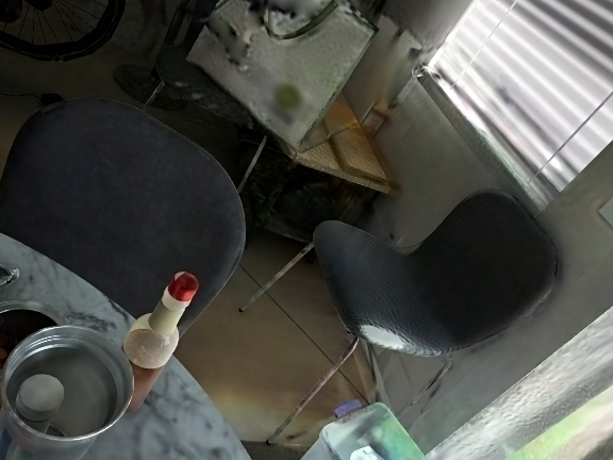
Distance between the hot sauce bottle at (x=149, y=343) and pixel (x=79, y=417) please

0.09 meters.

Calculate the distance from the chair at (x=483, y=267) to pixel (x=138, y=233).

0.97 meters.

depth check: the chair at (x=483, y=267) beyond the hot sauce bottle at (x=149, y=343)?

Yes.

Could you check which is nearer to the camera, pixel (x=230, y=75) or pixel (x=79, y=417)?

Pixel (x=79, y=417).

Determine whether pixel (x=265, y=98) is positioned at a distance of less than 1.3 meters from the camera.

No.

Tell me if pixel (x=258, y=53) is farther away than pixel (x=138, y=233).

Yes.

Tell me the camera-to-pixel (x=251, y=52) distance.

1.70 meters.

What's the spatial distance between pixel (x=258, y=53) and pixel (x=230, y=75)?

0.13 meters.

